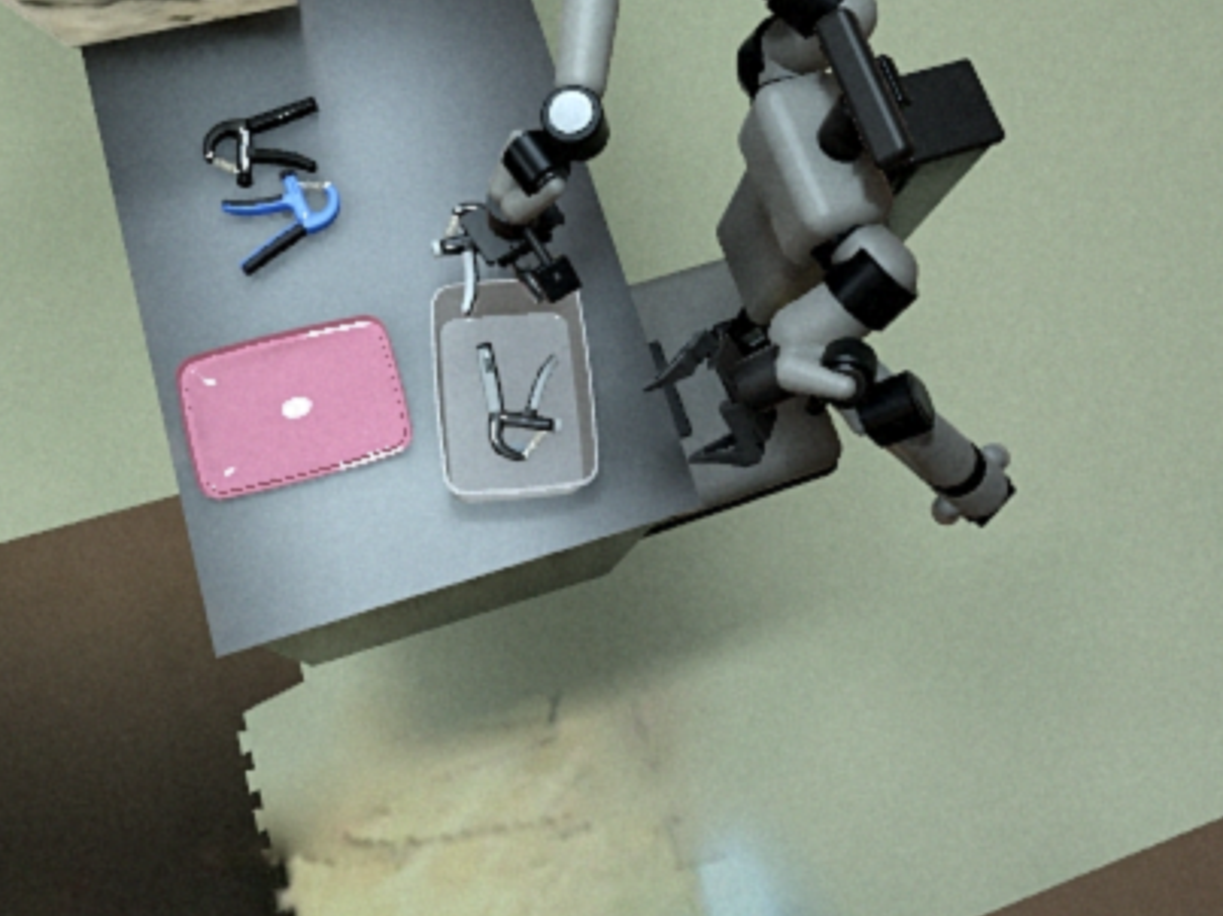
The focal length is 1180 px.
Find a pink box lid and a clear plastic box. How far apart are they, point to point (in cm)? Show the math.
Pink box lid: pixel (253, 426), depth ≈ 145.5 cm
Clear plastic box: pixel (535, 341), depth ≈ 153.9 cm
Gap across the image ≈ 35.8 cm
Depth gap = 153.9 − 145.5 = 8.4 cm
Distance = √(gap across the image² + depth gap²) = √(35.8² + 8.4²) = 36.8 cm
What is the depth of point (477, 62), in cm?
165.3
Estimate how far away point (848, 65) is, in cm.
121.4
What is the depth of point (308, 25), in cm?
163.4
